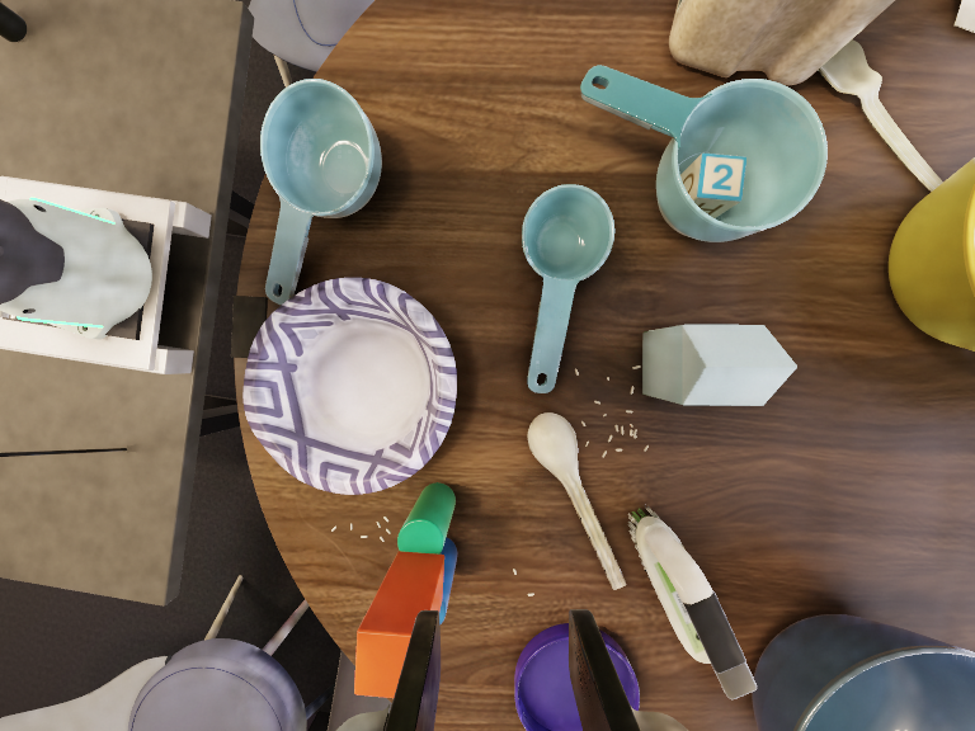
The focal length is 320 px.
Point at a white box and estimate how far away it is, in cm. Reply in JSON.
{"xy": [672, 369], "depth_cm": 21.1}
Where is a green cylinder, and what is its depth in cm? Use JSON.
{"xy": [429, 515], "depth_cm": 20.6}
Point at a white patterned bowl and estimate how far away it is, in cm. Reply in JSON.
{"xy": [378, 381], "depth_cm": 25.9}
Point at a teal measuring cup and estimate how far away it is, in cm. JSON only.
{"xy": [771, 146], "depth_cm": 21.9}
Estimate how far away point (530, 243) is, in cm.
24.1
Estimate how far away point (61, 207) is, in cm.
40.1
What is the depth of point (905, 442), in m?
0.25
